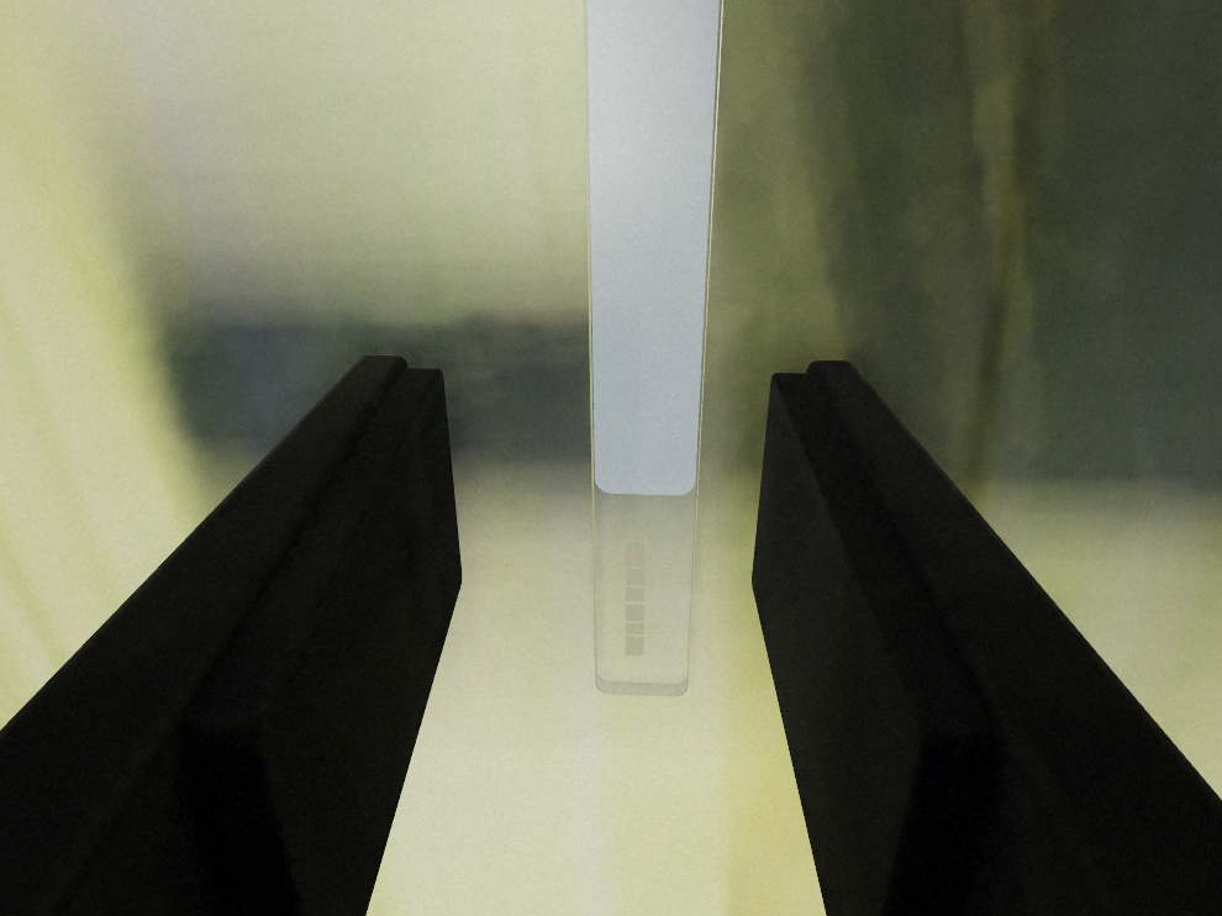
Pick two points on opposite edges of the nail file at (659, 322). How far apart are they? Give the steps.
Physical size ≈ 1.3 cm
Endpoints: (589, 322), (707, 322)
Size in the image = 707 - 589 = 118 px
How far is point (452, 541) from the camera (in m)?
0.07
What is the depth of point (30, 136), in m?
0.09
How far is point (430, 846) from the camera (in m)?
0.14
